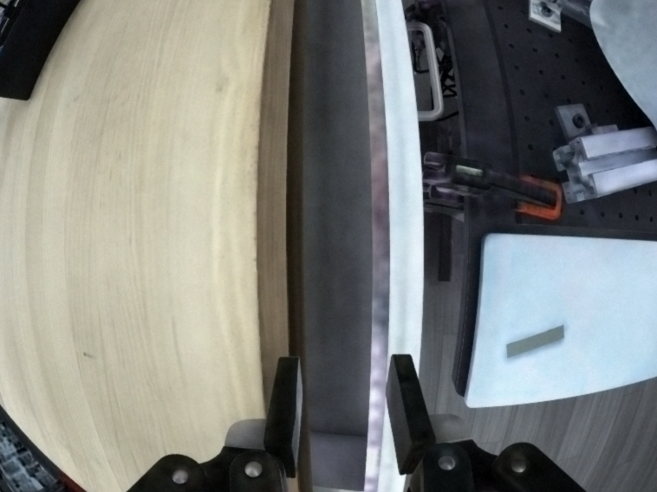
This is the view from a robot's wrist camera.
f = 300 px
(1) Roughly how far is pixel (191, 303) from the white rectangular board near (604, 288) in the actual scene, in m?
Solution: 0.313m.
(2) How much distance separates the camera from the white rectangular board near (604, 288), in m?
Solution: 0.186m.
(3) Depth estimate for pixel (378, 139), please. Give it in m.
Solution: 0.179m.
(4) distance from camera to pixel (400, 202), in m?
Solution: 0.152m.
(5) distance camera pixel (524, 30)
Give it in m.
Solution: 0.190m.
